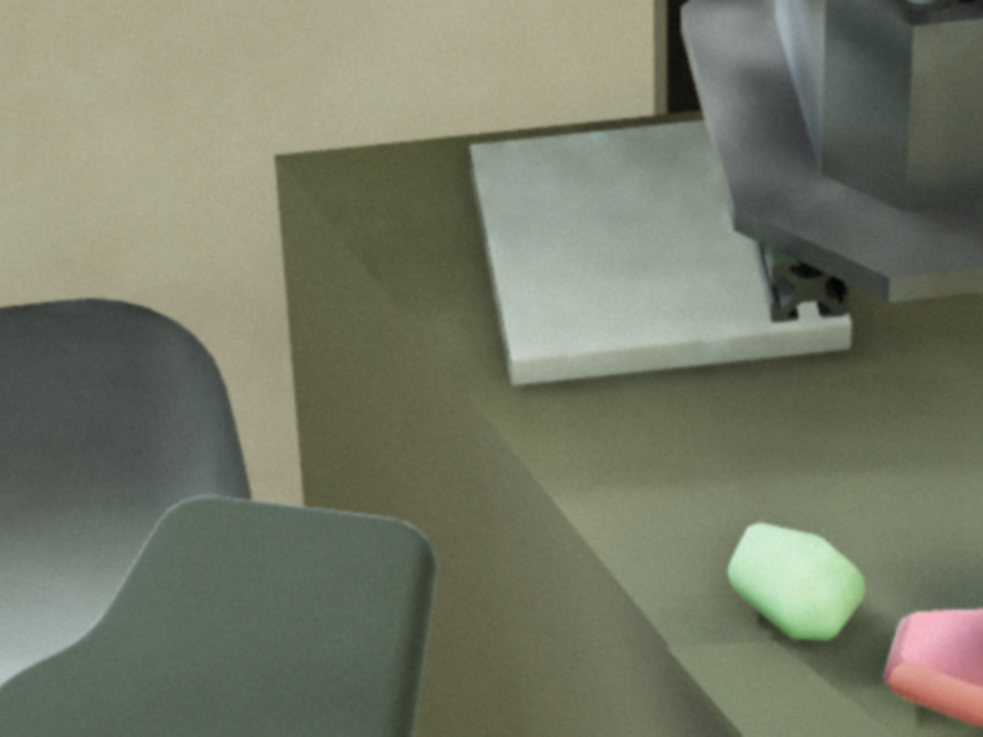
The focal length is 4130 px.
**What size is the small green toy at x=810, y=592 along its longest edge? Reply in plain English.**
It comes to about 4 cm.

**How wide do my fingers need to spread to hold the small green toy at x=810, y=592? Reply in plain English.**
My estimate is 3 cm.

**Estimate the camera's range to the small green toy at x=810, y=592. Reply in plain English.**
Around 121 cm.

